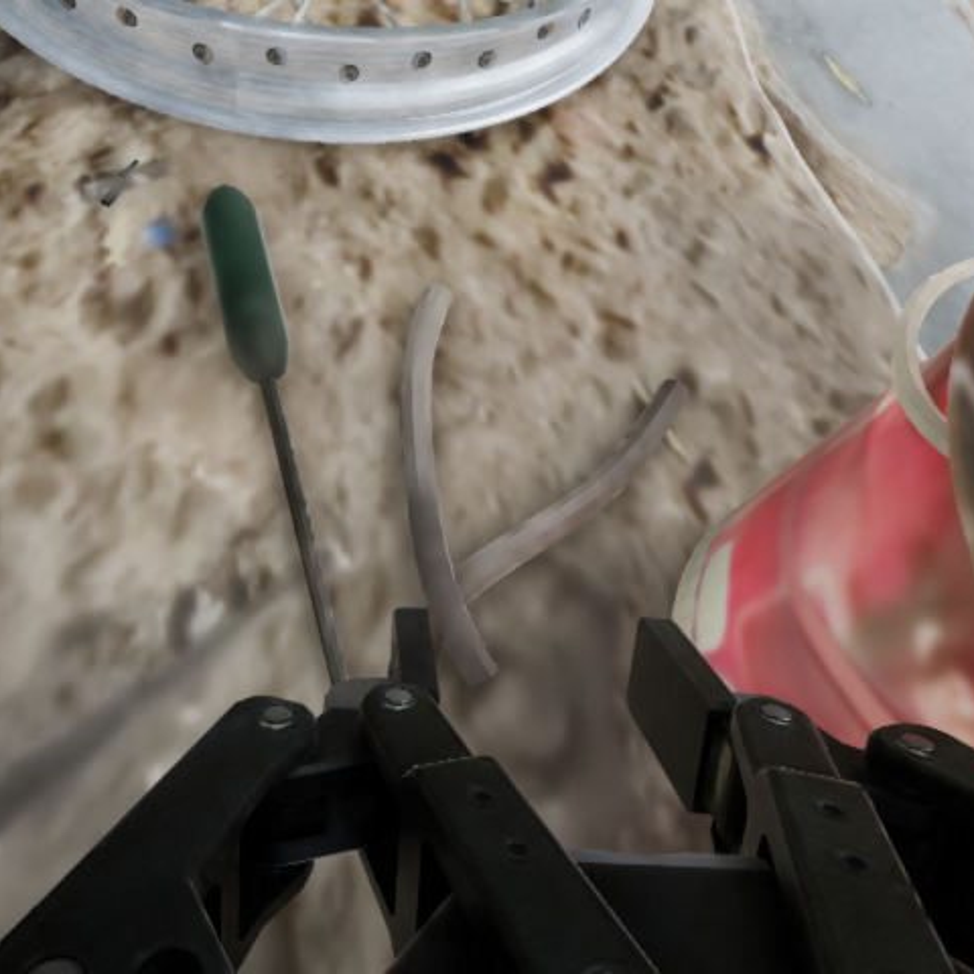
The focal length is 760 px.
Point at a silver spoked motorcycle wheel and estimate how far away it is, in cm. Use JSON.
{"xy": [155, 49], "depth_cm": 35.7}
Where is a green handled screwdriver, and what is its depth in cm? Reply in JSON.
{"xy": [226, 236], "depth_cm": 31.6}
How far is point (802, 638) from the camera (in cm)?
20.3
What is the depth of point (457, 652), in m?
0.27
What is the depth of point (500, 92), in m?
0.39
